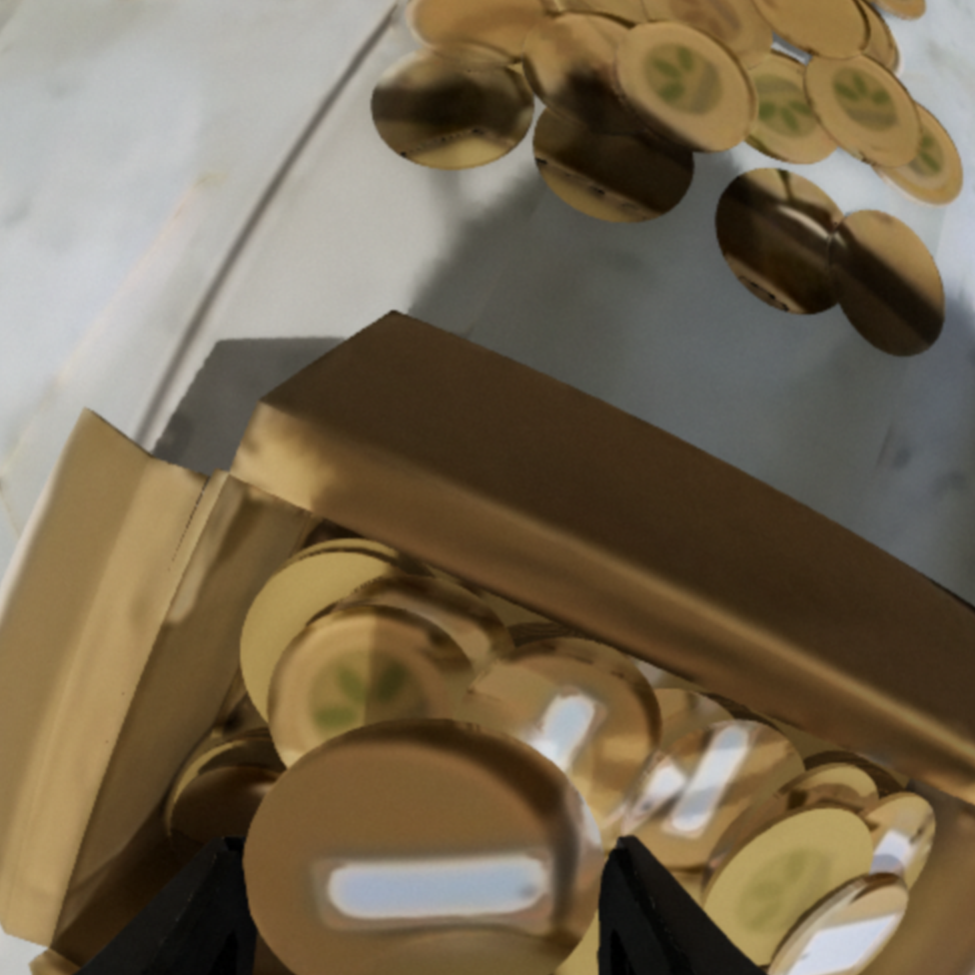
Input: I'm trying to aim at the shiny golden-brown disk at (x=879, y=281) — tell me the sideways and up/down shift.
Options: 0.154 meters to the left; 0.082 meters up | 0.154 meters to the right; 0.082 meters down | 0.154 meters to the left; 0.082 meters down | 0.154 meters to the right; 0.082 meters up
Output: 0.154 meters to the right; 0.082 meters up
Input: How much approach distance remains between the fingertips and the shiny golden-brown disk at (x=879, y=281)?
Options: 0.148 meters | 0.280 meters | 0.531 meters | 1.008 meters
Output: 0.148 meters
